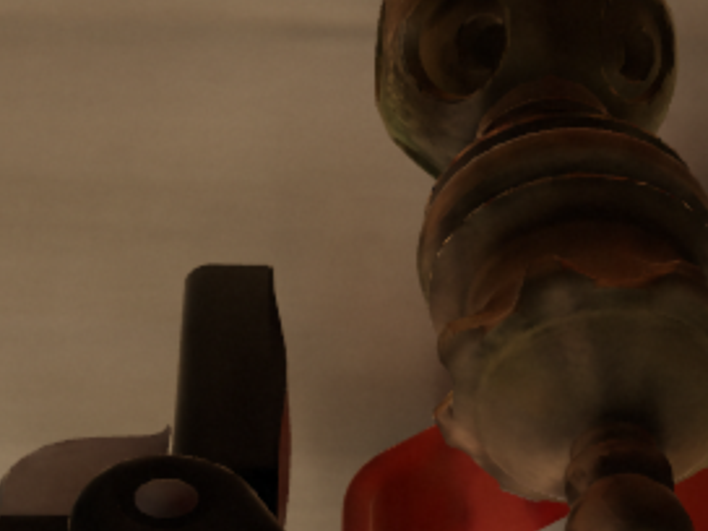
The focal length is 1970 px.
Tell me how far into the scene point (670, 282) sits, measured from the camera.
6.3 inches
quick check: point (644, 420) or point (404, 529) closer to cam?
point (644, 420)
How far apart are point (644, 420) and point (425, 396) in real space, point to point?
5.6 inches
